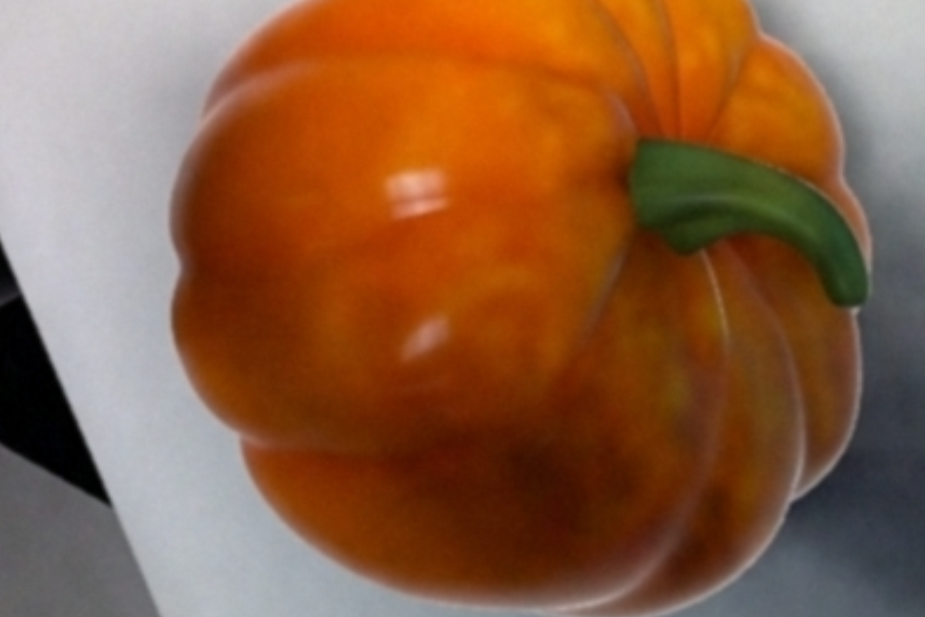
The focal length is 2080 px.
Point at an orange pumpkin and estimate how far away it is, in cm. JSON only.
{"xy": [466, 202], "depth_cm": 20.1}
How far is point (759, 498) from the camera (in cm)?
22.2
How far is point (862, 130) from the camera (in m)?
0.265
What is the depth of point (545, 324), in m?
0.202
